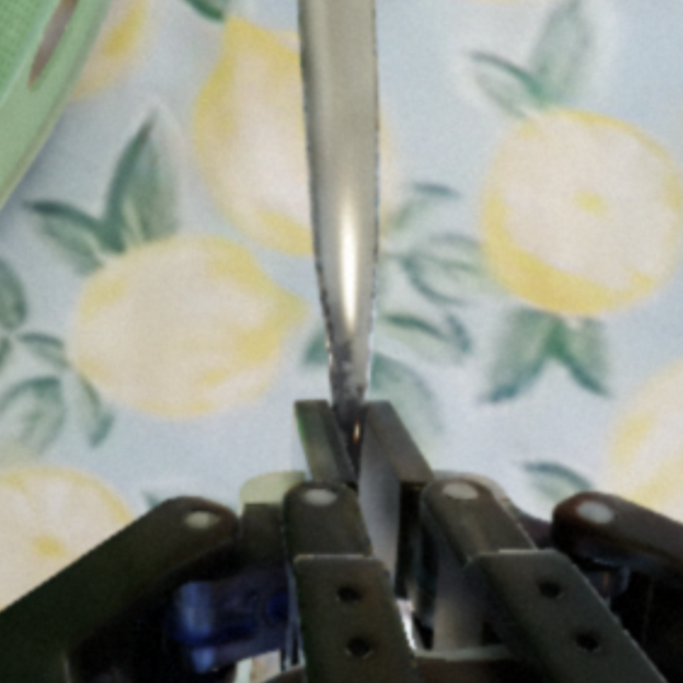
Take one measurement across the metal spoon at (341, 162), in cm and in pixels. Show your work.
Physical span ≈ 1.5 cm
Edge pixels: (306, 164), (379, 161)
Apparent span = √((379 - 306)² + (164 - 161)²) = 73 px
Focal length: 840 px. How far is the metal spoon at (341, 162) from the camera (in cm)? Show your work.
Depth = focal length × physical span / apparent span = 840 × 1.5 / 73 = 17.3 cm
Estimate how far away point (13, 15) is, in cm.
23.7
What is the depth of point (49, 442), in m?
0.31
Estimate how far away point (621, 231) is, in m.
0.31
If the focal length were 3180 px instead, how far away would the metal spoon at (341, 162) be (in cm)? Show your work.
Depth = focal length × physical span / apparent span = 3180 × 1.5 / 73 = 65.3 cm
